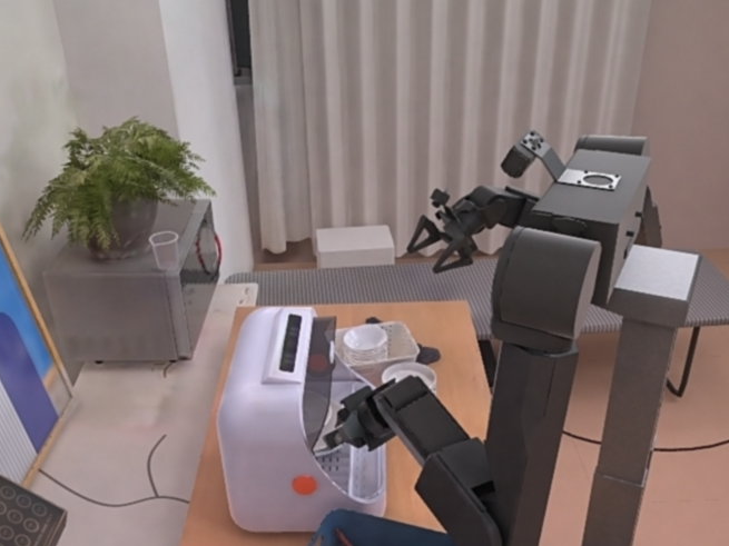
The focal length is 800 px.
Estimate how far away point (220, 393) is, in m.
1.77
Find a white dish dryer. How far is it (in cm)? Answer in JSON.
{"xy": [275, 482], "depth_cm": 132.0}
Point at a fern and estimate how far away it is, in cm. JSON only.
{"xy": [108, 184], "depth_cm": 180.9}
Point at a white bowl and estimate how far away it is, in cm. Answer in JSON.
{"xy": [372, 338], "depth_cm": 177.7}
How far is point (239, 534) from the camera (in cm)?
141.0
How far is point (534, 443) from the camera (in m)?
1.01
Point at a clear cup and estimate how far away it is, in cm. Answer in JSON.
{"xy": [164, 256], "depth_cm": 185.6}
